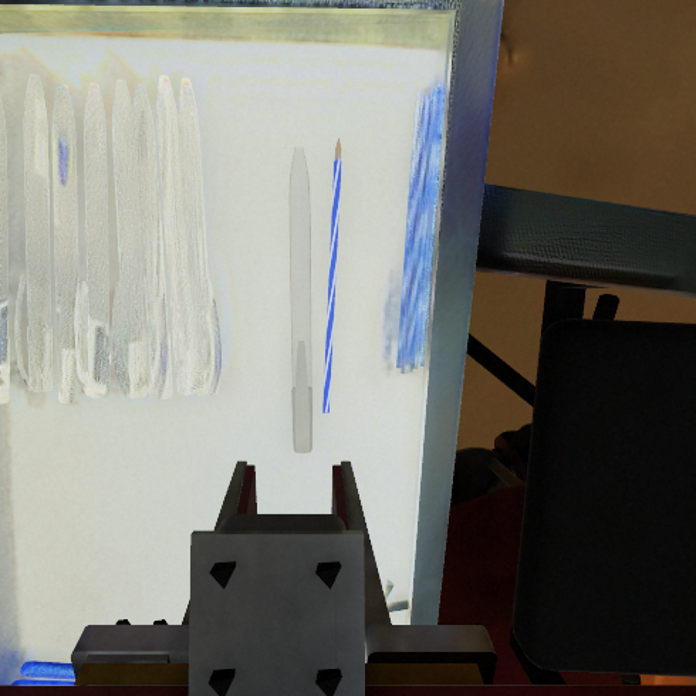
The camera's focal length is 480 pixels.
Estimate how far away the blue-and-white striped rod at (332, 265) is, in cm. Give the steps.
Actual size ≈ 11.6 cm
Edges: (325, 413), (339, 137)
Apparent size = √((339 − 325)² + (413 − 137)²) = 276 px
Depth = focal length × actual size ÷ apparent size = 480 × 11.6 ÷ 276 = 20.2 cm
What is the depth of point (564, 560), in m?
0.534
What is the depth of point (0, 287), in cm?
19.6
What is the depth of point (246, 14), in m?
0.185
